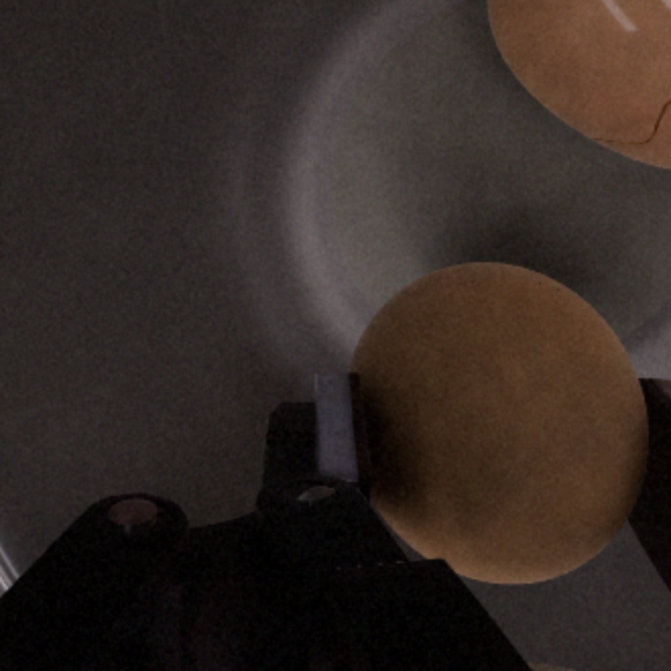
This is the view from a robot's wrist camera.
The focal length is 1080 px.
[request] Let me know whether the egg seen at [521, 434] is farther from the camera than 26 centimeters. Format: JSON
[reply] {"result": false}
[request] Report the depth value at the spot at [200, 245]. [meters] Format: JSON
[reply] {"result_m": 0.201}
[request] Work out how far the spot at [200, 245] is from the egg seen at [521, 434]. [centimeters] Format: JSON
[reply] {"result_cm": 8.6}
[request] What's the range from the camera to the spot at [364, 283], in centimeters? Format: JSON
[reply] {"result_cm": 21.6}
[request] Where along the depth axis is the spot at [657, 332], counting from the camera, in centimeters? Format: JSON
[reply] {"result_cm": 22.2}
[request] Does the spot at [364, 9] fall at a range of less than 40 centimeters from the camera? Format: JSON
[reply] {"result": true}
